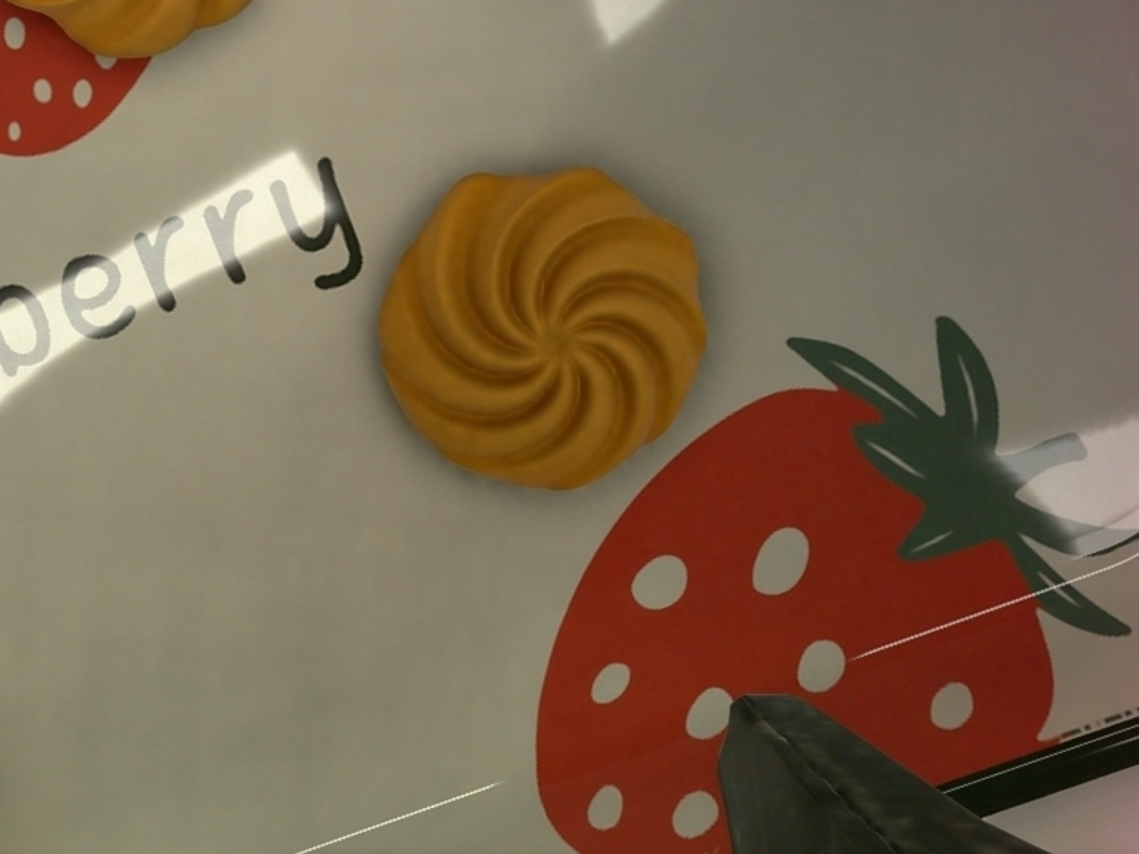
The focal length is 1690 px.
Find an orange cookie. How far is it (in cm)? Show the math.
Location: (509, 377)
Edge pixels: (448, 461), (638, 200)
Size in pixels = sqrt((638 - 448)^2 + (461 - 200)^2) = 323 px
Real size ≈ 4.2 cm
Distance from the camera = focal length * real size / size in pixels = 1690 * 4.2 / 323 = 22.0 cm
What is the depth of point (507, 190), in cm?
21.7
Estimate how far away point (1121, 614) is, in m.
0.229
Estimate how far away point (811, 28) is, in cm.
21.9
